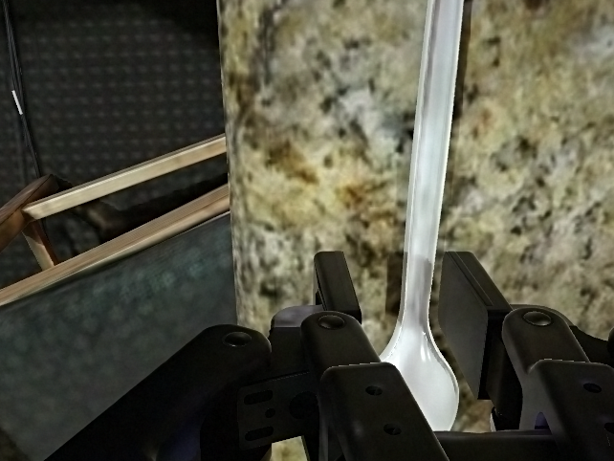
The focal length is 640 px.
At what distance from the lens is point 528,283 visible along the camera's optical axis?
204 mm

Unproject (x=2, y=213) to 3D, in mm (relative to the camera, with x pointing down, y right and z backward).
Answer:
(-25, -448, -921)

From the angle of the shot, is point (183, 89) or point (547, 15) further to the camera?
point (183, 89)

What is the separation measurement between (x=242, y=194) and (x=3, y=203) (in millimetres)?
1133

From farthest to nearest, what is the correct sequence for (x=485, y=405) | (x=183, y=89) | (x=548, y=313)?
(x=183, y=89), (x=485, y=405), (x=548, y=313)

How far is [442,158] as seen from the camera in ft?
0.609

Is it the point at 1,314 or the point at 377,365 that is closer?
the point at 377,365

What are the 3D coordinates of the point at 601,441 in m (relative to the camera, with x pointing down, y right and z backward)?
(0.028, 0.038, -0.084)

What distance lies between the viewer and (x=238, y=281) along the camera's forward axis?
20.7 cm

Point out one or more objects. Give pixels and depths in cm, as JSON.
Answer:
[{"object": "white spoon", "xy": [434, 400], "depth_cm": 20.3}]

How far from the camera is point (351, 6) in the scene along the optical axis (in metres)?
0.174

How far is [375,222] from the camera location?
0.195 meters

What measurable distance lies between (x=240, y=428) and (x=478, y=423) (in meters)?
0.131

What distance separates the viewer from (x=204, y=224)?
1.976 feet

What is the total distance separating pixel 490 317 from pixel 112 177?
86.3cm

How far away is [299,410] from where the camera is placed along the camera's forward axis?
12.0 centimetres

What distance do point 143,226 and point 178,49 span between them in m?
0.557

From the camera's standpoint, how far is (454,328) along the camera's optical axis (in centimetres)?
15.6
